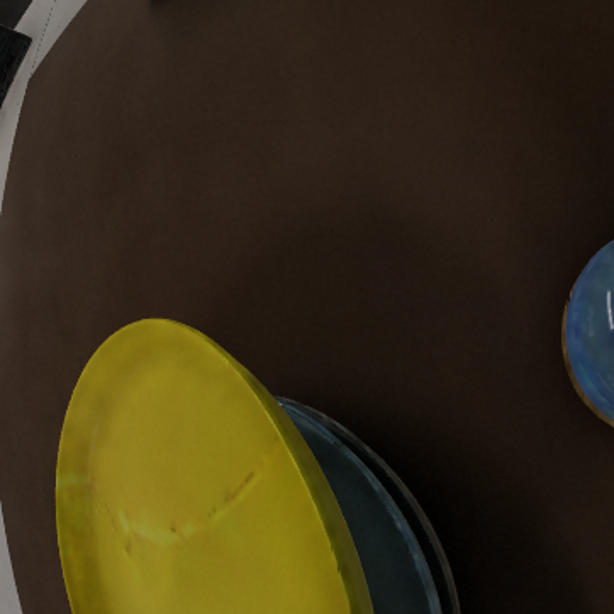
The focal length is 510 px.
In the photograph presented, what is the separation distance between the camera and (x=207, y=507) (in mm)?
154

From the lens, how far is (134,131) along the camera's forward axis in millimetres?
368

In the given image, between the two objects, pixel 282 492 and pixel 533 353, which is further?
pixel 533 353

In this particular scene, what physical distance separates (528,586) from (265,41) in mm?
309

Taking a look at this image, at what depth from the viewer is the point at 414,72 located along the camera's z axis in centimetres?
20.6

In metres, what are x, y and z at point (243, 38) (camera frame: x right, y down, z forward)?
(-0.048, -0.173, 0.297)

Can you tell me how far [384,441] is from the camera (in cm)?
18.8

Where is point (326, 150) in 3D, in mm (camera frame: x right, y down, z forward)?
(7, -73, 231)

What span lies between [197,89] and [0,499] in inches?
19.90

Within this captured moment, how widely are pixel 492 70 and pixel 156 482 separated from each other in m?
0.21

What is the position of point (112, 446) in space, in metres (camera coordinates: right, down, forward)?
(-0.086, 0.058, 0.205)

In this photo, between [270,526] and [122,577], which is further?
[122,577]

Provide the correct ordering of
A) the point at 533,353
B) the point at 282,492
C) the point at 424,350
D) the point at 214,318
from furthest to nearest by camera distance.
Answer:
the point at 214,318
the point at 424,350
the point at 533,353
the point at 282,492

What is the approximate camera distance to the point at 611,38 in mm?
149

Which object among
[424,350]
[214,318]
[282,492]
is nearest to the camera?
[282,492]

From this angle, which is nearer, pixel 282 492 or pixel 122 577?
pixel 282 492

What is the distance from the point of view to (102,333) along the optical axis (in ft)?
1.14

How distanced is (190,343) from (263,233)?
10.1cm

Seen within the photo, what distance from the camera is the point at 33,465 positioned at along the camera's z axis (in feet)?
1.40

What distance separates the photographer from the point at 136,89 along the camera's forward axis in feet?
1.26

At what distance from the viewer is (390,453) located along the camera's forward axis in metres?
0.18

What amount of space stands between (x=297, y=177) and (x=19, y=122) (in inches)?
25.58

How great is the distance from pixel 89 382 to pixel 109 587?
9.6 centimetres
